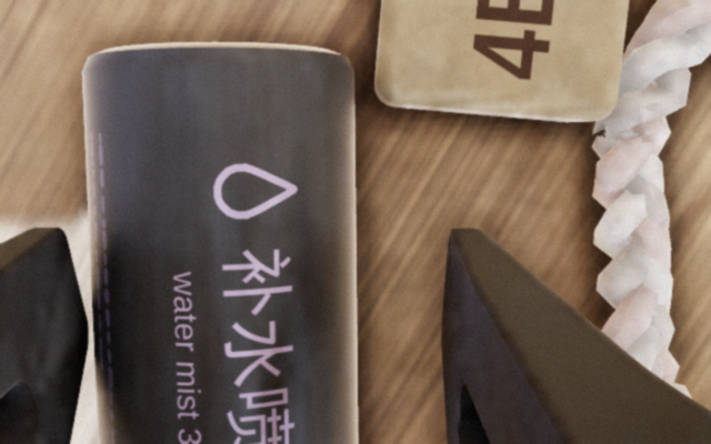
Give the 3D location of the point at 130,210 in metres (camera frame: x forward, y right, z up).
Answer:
(0.076, -0.020, 0.001)

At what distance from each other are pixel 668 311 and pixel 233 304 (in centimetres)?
5.0

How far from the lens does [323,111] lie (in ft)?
0.257

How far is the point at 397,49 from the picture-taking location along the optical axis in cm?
8.5

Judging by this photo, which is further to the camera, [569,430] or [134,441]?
[134,441]

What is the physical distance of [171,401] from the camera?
0.076m

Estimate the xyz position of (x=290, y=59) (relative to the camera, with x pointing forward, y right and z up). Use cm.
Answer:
(7.5, -0.6, 1.4)

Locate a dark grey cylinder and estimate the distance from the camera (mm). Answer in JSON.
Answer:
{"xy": [249, 289], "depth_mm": 75}

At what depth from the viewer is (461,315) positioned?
7.0 centimetres

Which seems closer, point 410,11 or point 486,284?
point 486,284

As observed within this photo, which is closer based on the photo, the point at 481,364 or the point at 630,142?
the point at 481,364

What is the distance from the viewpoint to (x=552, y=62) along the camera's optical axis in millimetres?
85

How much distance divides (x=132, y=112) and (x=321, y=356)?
0.028 m

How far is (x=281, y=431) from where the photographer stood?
3.07 inches

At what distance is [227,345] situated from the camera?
2.97 inches

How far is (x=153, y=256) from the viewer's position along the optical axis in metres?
0.075

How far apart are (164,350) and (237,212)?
0.014m

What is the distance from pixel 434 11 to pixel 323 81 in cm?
1.5
